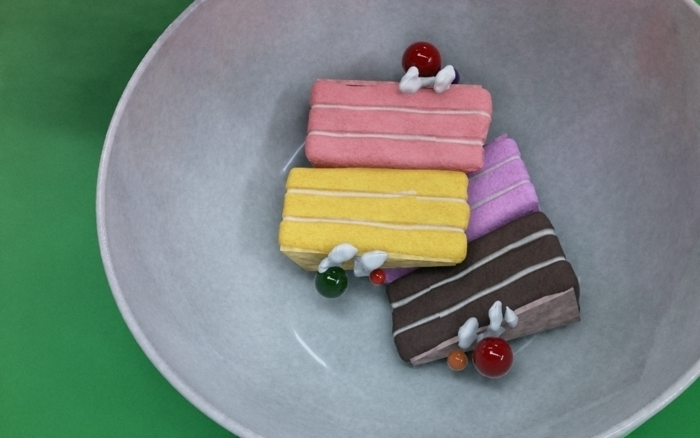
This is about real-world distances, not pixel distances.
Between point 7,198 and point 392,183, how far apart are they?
0.185m

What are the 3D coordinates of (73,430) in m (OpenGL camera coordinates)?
(-0.105, -0.080, -0.320)

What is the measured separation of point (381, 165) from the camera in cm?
30.8

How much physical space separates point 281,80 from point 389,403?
132 millimetres

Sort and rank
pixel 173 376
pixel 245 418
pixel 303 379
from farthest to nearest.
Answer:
pixel 303 379
pixel 245 418
pixel 173 376

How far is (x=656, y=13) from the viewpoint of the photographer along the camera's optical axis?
0.280 metres

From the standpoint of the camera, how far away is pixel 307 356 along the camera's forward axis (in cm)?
30.7

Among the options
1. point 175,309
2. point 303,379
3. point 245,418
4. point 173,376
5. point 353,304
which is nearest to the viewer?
point 173,376

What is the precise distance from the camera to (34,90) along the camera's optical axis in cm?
40.8

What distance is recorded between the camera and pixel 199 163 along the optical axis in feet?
1.029

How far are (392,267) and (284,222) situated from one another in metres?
0.043

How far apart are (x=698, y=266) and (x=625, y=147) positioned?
0.201ft

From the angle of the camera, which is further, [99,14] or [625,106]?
[99,14]

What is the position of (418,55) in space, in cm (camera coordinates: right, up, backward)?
(2.5, 6.1, -31.3)

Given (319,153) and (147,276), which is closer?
(147,276)

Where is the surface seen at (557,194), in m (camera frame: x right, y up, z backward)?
(0.081, 0.010, -0.329)

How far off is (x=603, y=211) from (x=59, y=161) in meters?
0.240

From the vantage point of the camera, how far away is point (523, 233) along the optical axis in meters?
0.294

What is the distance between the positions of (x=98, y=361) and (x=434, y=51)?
178 mm

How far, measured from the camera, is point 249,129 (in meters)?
0.331

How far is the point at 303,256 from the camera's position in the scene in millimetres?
307

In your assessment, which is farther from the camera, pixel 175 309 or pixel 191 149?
pixel 191 149

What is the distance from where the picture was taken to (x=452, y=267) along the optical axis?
30.2 cm
